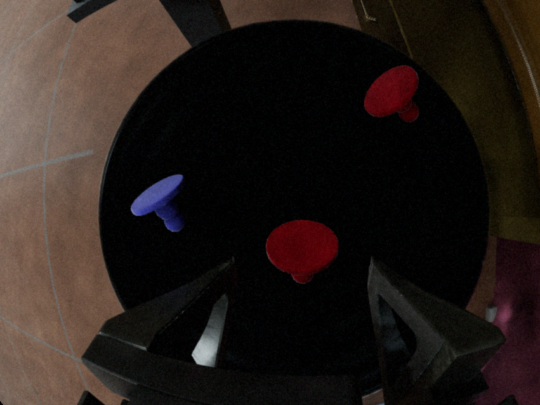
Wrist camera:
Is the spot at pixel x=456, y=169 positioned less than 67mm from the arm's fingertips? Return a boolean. False
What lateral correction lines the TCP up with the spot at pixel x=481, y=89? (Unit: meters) Right 0.159m
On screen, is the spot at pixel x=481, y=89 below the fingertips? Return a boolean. False
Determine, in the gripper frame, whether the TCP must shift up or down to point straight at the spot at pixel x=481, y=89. Up
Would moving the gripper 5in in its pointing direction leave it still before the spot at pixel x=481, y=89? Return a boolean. False
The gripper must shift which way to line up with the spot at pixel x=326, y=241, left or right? Right
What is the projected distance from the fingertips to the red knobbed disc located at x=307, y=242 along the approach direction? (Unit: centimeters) 2.0cm
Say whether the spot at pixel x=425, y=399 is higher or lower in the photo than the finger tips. Lower
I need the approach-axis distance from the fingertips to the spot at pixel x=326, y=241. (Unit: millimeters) 21mm
